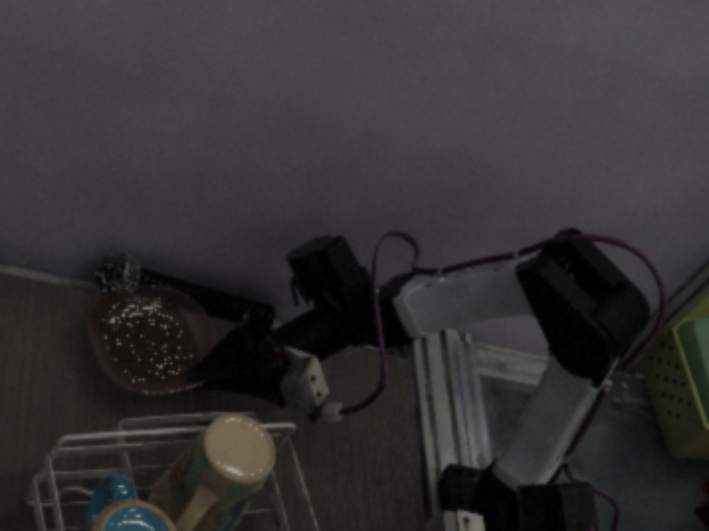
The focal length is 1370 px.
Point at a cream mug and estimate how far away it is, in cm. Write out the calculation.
Position in the image: (201, 506)
Opposite edges: (182, 452), (245, 509)
Apparent size = √((245 − 182)² + (509 − 452)²) = 85 px
Actual size ≈ 8.2 cm
Depth = focal length × actual size ÷ apparent size = 1370 × 8.2 ÷ 85 = 132.2 cm
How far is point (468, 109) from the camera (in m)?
1.46
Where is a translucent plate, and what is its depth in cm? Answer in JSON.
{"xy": [157, 349], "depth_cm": 153.6}
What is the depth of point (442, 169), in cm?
153.5
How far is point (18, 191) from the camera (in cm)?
151.7
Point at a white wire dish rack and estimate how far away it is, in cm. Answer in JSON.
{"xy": [56, 452], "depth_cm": 130.6}
